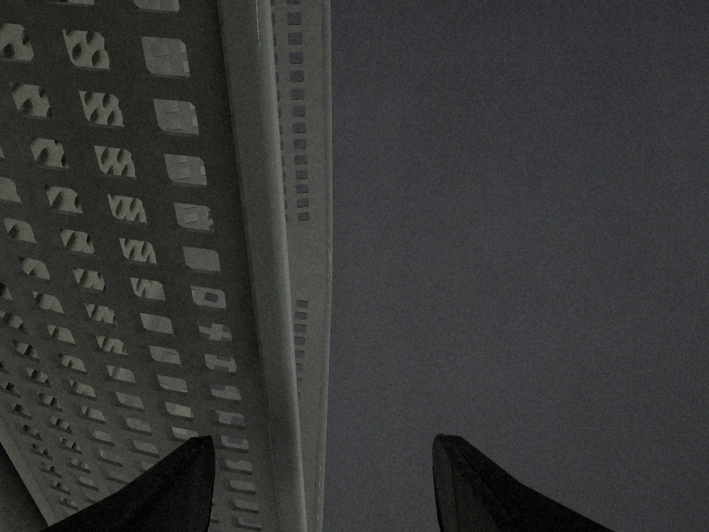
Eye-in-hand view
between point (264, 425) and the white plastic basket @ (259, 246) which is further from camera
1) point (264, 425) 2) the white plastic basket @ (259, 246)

1

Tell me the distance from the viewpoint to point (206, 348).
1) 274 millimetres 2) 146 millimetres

2

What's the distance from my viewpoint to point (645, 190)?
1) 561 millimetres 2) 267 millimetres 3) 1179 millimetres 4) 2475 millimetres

1

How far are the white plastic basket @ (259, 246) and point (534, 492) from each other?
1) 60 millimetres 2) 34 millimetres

1

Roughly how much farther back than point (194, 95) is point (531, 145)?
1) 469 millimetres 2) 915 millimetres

1

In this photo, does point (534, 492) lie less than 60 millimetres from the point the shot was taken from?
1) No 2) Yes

1

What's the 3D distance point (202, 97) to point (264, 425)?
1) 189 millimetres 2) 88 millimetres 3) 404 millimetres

2

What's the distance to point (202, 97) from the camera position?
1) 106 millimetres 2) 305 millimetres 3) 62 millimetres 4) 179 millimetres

1

